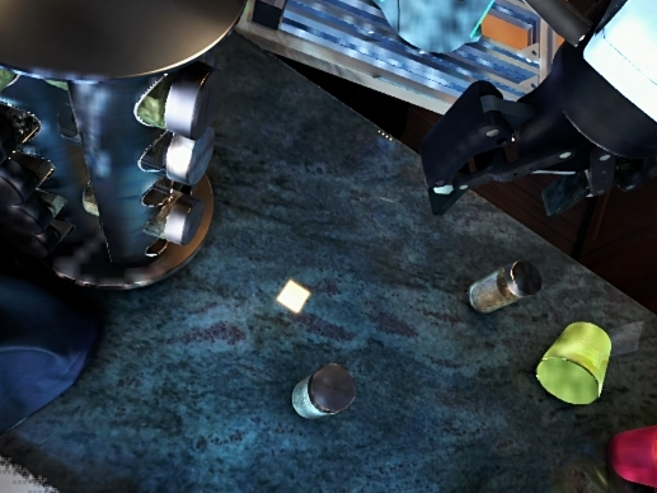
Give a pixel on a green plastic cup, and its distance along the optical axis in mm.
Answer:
(589, 353), 583 mm

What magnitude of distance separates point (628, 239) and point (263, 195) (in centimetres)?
138.8

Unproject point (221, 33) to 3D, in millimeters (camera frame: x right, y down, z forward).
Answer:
(-57, -114, 270)

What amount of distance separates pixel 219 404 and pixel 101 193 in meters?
0.253

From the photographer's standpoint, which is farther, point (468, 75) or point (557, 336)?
point (468, 75)

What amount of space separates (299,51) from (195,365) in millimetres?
480

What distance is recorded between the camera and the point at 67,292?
19.97 inches

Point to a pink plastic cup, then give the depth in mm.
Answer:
(641,442), 565 mm

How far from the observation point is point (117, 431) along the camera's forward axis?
0.479 meters

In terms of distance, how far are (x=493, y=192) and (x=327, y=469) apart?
1.628 m

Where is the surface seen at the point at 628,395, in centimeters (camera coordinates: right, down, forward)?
(41.5, 20.7, 66.1)

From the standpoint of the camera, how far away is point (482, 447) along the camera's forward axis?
1.885 feet

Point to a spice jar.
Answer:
[26,122]

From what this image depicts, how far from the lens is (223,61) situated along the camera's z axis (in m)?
0.677

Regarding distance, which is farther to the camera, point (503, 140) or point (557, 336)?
point (557, 336)

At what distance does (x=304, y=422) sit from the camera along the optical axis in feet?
1.737

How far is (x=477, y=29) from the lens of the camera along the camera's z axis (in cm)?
77.3

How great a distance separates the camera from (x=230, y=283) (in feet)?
1.852

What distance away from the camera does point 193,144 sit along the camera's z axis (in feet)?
1.067

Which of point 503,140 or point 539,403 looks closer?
point 503,140
